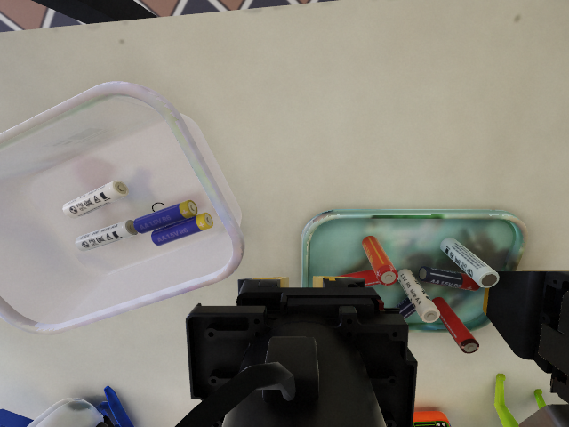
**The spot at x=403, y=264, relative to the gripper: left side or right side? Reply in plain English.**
My answer: right.

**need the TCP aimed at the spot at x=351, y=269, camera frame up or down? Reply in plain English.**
Head up to aim at the spot at x=351, y=269.

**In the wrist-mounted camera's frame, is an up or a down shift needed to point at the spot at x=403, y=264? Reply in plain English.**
Up, as the camera sees it.

